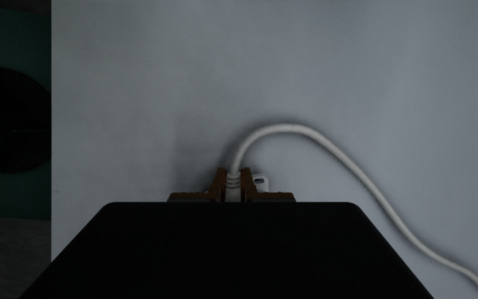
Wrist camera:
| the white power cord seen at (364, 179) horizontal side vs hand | right |
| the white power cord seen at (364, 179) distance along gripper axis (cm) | 2.0 |
